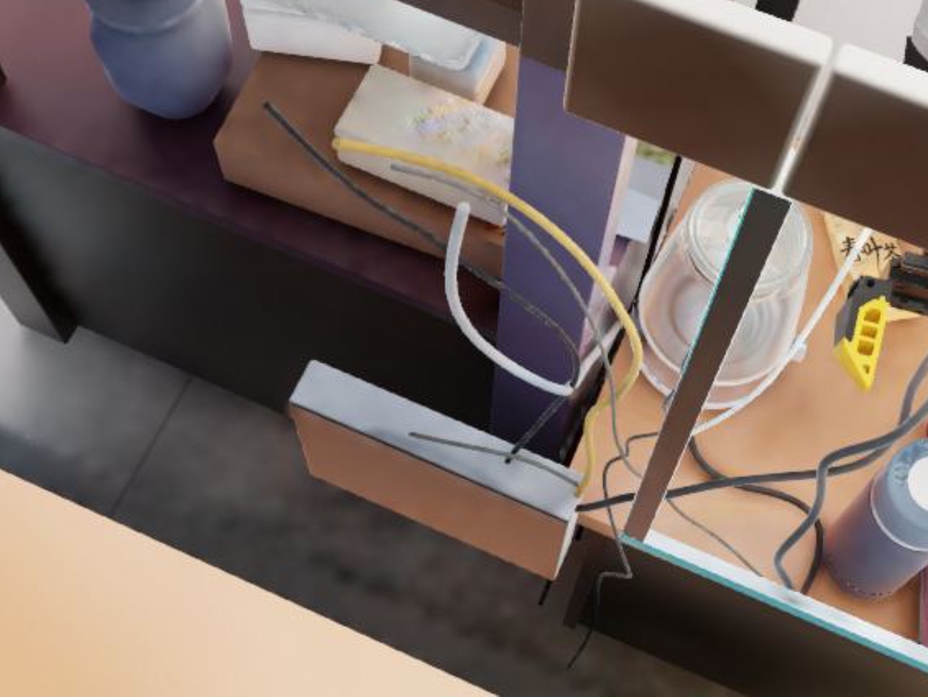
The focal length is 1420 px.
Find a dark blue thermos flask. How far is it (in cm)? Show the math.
Position in the image: (859, 551)
Edges: (842, 511), (911, 577)
Apparent size = √((911 - 842)² + (577 - 511)²) = 95 px
Actual size ≈ 6.4 cm
Depth = focal length × actual size / apparent size = 1420 × 6.4 / 95 = 95.7 cm
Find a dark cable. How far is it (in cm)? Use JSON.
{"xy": [904, 411], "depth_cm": 75.9}
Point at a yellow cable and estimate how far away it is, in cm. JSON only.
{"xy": [631, 327], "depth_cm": 83.1}
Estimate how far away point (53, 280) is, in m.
1.47
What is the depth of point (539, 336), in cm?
100.3
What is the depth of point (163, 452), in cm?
154.3
